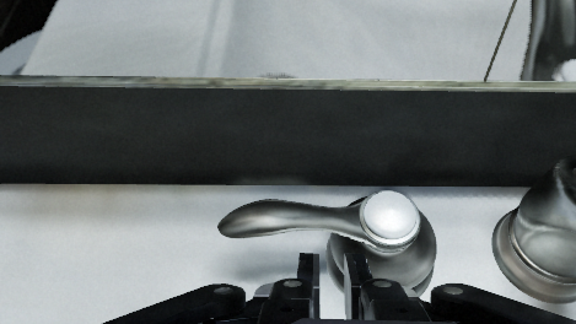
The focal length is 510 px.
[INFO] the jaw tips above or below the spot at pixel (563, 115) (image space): below
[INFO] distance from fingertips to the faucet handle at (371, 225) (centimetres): 7
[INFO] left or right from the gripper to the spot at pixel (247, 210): left
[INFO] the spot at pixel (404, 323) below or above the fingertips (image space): below
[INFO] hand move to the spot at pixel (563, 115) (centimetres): right by 13, up by 6 and forward by 10
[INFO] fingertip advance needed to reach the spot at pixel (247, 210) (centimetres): 6
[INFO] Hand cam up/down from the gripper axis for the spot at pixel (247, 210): up
